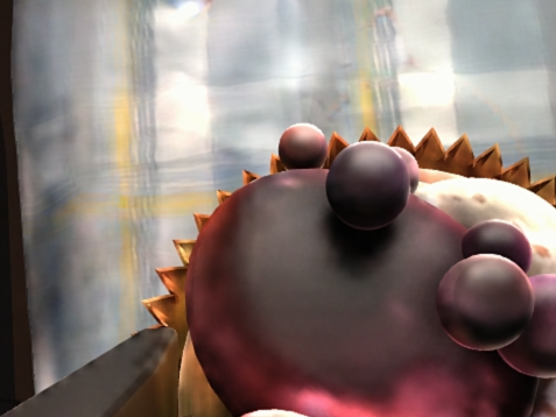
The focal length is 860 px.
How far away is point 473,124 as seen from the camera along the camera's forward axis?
0.307 m

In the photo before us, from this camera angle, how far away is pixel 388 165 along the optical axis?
7.9 cm

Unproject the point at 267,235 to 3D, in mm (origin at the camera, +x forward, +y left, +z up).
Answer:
(84, 1, -3)

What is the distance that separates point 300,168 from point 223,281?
0.017m

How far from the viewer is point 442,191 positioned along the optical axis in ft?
0.302

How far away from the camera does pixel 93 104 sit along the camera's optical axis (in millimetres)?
316

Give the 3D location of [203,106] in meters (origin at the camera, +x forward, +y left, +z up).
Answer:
(0.313, 0.027, 0.037)

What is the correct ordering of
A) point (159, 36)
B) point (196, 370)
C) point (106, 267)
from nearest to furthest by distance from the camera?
point (196, 370)
point (106, 267)
point (159, 36)

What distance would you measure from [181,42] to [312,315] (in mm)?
253

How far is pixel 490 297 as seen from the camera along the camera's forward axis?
65mm

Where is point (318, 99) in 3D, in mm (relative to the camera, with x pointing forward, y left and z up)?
(312, -15, 40)

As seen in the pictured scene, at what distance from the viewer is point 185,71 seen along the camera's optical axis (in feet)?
1.041

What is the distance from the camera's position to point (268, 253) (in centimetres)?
8.3

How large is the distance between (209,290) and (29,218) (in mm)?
238

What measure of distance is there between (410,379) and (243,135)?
0.237 meters

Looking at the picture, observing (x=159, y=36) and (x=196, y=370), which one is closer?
(x=196, y=370)

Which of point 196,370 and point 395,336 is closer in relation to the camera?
point 395,336

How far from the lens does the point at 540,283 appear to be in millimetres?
74

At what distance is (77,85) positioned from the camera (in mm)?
318

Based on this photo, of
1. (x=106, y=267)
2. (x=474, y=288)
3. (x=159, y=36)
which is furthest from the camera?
(x=159, y=36)

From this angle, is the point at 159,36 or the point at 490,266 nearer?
the point at 490,266

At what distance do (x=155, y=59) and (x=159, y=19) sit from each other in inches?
0.65

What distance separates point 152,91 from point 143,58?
0.53 inches
